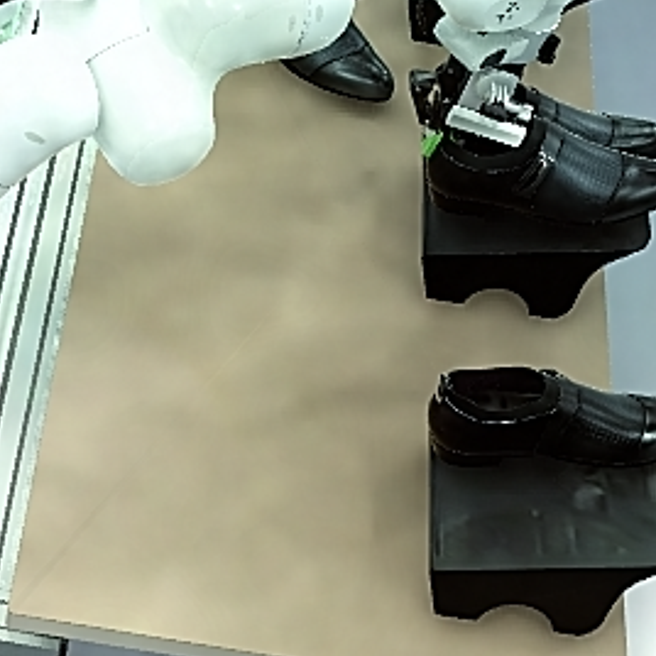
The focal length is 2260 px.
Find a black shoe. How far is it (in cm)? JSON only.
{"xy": [569, 184], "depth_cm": 244.5}
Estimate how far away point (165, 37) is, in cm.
202.7
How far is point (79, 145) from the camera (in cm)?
280.9
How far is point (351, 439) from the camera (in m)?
2.346
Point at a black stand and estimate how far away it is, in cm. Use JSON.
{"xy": [522, 547], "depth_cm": 217.1}
